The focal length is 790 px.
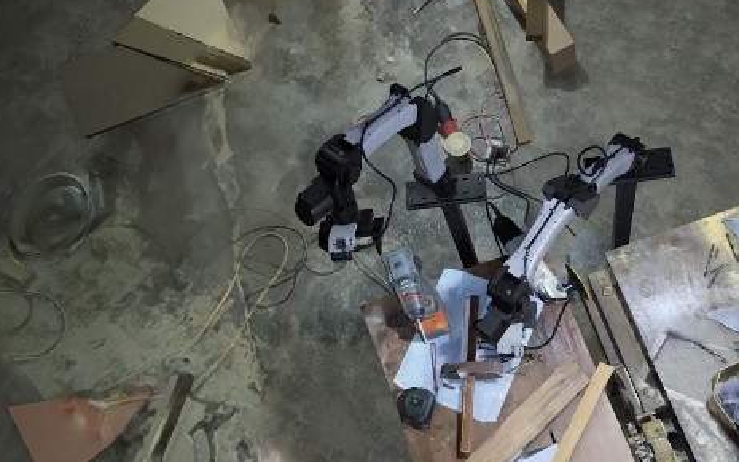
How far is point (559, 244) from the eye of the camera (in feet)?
9.35

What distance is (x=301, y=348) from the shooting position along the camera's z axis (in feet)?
9.69

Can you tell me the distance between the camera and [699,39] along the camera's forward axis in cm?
302.0

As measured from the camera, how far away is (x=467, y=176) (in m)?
2.06

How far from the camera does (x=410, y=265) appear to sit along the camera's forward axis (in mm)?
1690

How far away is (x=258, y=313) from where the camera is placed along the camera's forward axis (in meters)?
3.05

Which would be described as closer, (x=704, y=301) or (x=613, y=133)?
(x=704, y=301)

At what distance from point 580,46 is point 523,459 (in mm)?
1912

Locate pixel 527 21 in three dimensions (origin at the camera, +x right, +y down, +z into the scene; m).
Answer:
(0.580, -0.766, 2.917)

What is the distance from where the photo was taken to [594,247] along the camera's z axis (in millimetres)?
2810

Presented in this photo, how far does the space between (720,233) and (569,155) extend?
3.749ft

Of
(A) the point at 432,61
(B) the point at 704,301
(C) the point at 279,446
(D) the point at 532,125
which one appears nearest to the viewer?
(B) the point at 704,301

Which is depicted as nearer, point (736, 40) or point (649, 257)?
point (649, 257)

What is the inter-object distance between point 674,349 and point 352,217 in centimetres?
80.0

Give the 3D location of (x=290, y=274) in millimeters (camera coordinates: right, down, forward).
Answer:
(-307, 171, 3082)

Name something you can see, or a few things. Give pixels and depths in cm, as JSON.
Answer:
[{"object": "reddish triangular sheet", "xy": [82, 442], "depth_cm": 302.6}]

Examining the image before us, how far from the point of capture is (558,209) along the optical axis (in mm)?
1620

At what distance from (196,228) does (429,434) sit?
1743 millimetres
